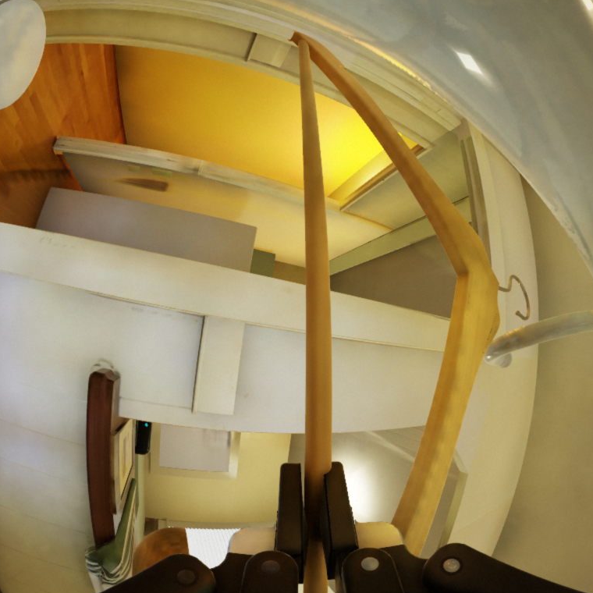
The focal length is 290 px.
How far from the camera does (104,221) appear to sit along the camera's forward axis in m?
1.484

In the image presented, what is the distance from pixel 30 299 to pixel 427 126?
1466 mm

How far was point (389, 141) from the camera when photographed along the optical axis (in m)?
0.171

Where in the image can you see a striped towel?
[112, 565]

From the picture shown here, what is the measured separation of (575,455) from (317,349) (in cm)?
139.7

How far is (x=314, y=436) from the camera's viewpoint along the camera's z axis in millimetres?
84

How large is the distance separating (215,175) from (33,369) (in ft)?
5.081

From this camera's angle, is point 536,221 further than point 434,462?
Yes

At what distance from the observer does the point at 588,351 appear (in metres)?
0.734

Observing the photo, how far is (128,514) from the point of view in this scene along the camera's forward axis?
16.06 inches

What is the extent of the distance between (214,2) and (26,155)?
1292mm

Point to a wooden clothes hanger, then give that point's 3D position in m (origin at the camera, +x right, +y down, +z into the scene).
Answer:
(469, 303), at (0.099, 0.004, 0.146)

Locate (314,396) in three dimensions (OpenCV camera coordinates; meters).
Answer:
(0.006, 0.032, 0.089)

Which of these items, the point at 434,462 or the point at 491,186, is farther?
the point at 491,186

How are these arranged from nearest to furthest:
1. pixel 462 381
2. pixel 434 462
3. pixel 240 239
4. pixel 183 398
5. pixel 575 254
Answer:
pixel 434 462, pixel 462 381, pixel 183 398, pixel 575 254, pixel 240 239

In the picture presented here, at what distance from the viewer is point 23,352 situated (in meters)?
0.338

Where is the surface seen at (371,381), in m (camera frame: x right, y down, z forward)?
(0.162, 0.183, 0.592)

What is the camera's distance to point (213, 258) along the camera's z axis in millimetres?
1735

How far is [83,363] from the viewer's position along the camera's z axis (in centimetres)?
38.5
